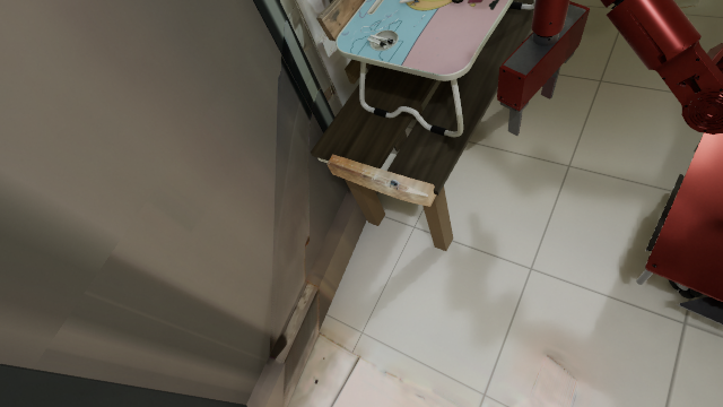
Prompt: Need depth of the surface at (x=273, y=40) from the camera.
[A] 1.558m [B] 1.089m
Response: [B] 1.089m

Prompt: Could you work out the distance between the surface at (x=279, y=390) and the surface at (x=273, y=40)?
[A] 1.100m [B] 0.570m [C] 2.123m
Response: [A] 1.100m

Prompt: Out of the surface at (x=226, y=68) and the surface at (x=2, y=361), which is closer in?
[A] the surface at (x=2, y=361) [B] the surface at (x=226, y=68)
Response: [A] the surface at (x=2, y=361)

Prompt: Nearer to camera: the surface at (x=323, y=285), or the surface at (x=202, y=250)?
[A] the surface at (x=202, y=250) [B] the surface at (x=323, y=285)
Response: [A] the surface at (x=202, y=250)

Prompt: Distance between the surface at (x=323, y=285) and the surface at (x=202, y=250) please
[A] 0.283m [B] 0.852m [C] 0.408m [D] 0.590m
Response: [D] 0.590m

Prompt: Estimate how far from the lens the surface at (x=279, y=390) is.
[A] 0.471m [B] 1.406m [C] 0.814m [D] 2.428m
Response: [B] 1.406m

Prompt: From this vantage point, how far off is the surface at (x=285, y=163)?
[A] 1.256m [B] 0.648m
Response: [A] 1.256m

